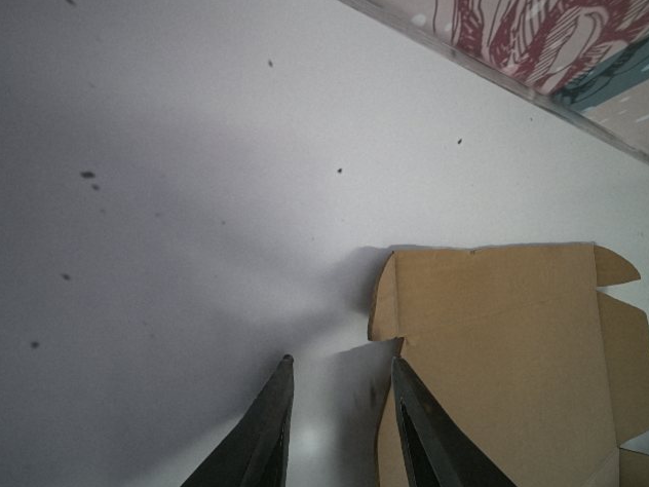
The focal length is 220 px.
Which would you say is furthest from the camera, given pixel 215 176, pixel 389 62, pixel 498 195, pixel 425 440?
pixel 498 195

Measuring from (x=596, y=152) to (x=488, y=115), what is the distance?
21.7 centimetres

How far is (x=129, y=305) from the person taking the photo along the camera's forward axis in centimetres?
7.7

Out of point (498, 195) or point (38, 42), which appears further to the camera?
point (498, 195)

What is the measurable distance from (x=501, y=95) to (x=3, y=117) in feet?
0.95

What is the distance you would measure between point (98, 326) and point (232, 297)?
0.04 meters

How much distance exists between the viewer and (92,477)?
7.1 centimetres

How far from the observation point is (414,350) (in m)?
0.12

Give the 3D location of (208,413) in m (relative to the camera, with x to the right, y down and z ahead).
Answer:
(-0.044, 0.065, 0.085)

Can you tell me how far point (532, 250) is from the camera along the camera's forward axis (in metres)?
0.18

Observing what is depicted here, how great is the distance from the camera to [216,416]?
8.6 cm

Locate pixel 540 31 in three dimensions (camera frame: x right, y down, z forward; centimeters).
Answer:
(18.5, -18.2, 18.7)

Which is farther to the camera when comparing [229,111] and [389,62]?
[389,62]

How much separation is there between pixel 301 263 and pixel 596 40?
0.34 meters

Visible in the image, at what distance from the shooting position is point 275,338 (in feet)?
0.32

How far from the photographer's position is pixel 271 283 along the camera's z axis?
0.10m

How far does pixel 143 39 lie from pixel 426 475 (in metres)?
0.18

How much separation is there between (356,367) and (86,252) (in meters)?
0.12

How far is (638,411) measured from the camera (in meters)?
0.22

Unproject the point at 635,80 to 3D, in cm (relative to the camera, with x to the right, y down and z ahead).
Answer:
(34.8, -18.3, 24.4)

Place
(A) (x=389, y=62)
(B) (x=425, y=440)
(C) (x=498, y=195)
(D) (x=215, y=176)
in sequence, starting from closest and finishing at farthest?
(B) (x=425, y=440) → (D) (x=215, y=176) → (A) (x=389, y=62) → (C) (x=498, y=195)

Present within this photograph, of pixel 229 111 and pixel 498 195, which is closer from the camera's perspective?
pixel 229 111

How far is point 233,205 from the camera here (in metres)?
0.09
